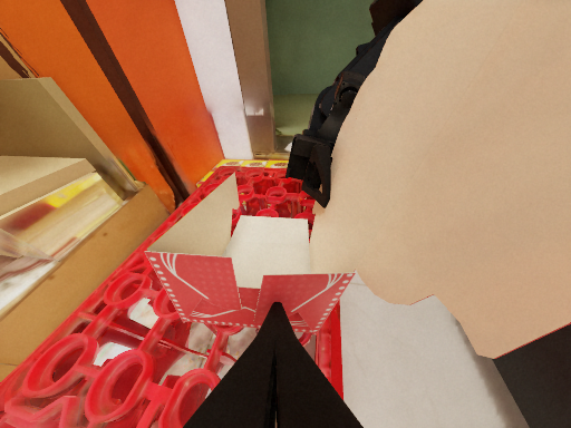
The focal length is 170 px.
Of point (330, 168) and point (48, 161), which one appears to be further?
point (48, 161)

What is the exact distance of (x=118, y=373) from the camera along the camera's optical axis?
14.8 cm

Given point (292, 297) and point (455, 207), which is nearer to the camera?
point (455, 207)

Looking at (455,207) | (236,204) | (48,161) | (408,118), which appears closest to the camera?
(455,207)

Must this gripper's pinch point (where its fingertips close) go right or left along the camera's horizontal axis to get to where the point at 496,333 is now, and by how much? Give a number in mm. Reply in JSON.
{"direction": "right", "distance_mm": 48}

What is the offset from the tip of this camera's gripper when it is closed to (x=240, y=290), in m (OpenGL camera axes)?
(-0.025, 0.006, -0.014)

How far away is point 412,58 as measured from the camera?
0.275 ft

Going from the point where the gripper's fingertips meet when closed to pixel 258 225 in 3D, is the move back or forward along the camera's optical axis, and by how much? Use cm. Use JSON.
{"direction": "forward", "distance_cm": 15.2}

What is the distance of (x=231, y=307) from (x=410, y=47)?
0.615ft

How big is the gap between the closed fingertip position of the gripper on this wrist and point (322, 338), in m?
0.099

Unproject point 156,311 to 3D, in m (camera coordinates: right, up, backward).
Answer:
(-0.135, -0.102, -0.175)

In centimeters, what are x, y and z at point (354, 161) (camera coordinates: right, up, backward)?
(5.3, 4.1, -13.0)

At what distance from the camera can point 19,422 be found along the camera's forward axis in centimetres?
13.1

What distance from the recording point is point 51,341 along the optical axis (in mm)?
161

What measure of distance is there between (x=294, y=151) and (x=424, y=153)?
0.170m

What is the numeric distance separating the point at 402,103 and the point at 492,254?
0.264 feet

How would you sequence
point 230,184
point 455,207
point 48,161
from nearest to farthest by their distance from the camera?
point 455,207, point 230,184, point 48,161

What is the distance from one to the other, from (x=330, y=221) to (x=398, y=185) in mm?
84

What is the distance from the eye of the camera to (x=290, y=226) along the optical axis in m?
0.248

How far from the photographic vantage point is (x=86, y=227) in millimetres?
305

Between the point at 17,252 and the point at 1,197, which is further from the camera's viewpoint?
the point at 17,252

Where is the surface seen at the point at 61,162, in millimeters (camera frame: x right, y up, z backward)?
(-403, 94, -302)

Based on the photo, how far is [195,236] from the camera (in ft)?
0.481

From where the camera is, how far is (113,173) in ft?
1.140

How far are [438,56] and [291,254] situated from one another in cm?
18.8

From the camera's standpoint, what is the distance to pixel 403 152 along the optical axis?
7.5 centimetres

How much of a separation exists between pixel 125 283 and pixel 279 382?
0.264 meters
